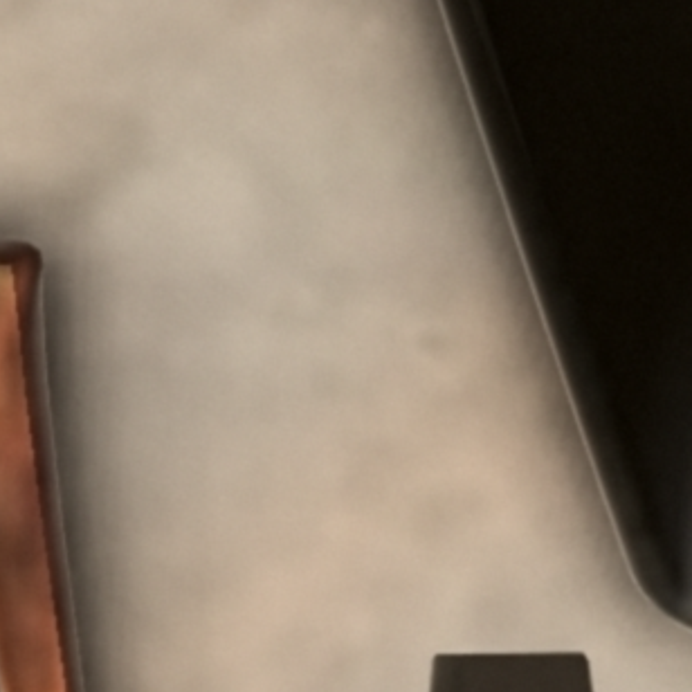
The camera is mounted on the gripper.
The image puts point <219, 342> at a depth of 18.4 centimetres.
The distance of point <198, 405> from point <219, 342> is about 0.7 centimetres.
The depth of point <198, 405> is 18.6 centimetres.
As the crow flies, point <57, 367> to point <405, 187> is 4.2 centimetres.
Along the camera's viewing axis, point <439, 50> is 17.5 centimetres out.
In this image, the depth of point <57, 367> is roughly 18.5 centimetres.
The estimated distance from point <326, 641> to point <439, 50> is 6.7 centimetres.
